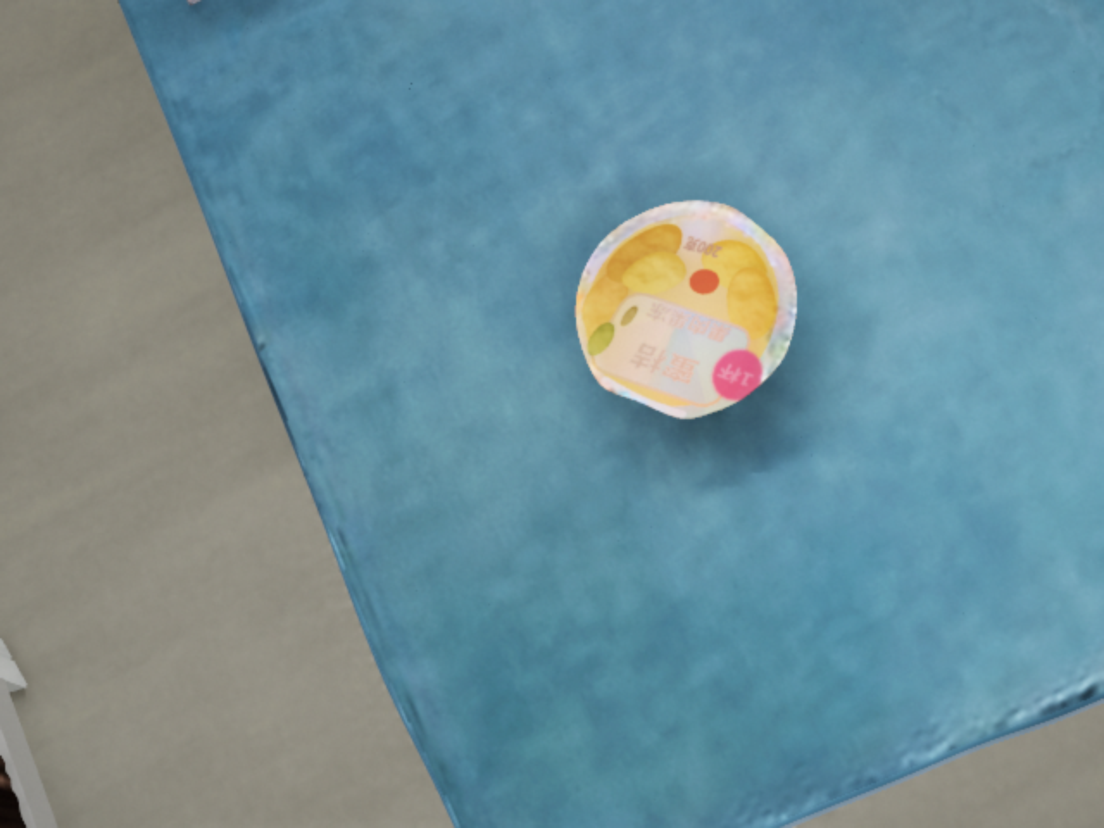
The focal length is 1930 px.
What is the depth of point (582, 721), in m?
0.795
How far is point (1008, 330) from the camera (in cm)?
81.0
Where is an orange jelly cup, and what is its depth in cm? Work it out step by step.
Location: (668, 344)
Edge pixels: (586, 265), (788, 346)
Size in the image = √((788 - 586)² + (346 - 265)²) = 218 px
Physical size ≈ 9.1 cm
Depth = focal length · physical size / size in the image = 1930 · 9.1 / 218 = 80.6 cm
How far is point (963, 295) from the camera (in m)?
0.818
